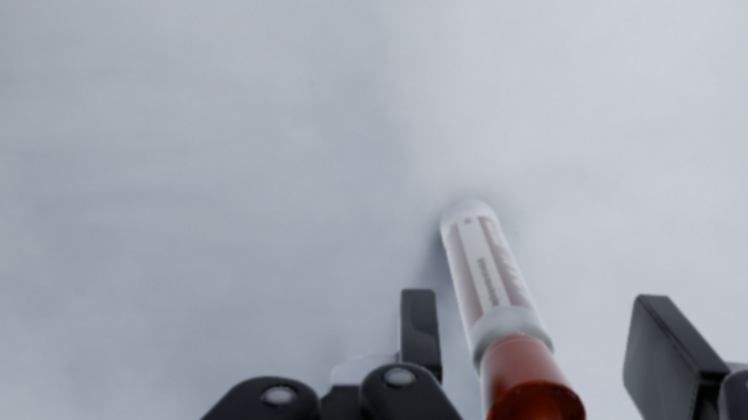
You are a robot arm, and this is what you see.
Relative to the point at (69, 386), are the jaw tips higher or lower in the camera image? higher
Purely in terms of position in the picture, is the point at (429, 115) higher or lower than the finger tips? higher
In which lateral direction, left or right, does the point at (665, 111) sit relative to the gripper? right
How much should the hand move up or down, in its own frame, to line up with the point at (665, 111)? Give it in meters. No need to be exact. 0.03 m up
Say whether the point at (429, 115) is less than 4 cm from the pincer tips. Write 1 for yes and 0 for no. 0
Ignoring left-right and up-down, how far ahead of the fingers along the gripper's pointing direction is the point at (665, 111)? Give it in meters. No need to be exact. 0.08 m
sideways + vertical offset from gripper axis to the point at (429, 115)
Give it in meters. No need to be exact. 0.02 m left and 0.03 m up
